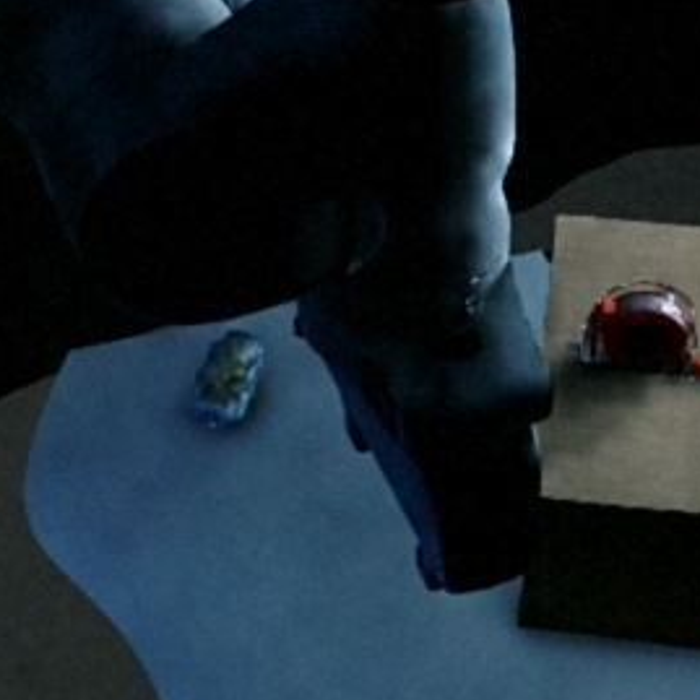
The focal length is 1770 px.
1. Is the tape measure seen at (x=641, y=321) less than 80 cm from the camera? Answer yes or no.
No.
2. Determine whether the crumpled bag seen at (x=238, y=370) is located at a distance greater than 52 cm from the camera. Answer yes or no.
Yes.
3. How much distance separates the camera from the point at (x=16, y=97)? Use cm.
69 cm.
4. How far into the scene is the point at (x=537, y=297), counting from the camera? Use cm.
140 cm.
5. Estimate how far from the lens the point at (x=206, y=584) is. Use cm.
119 cm.
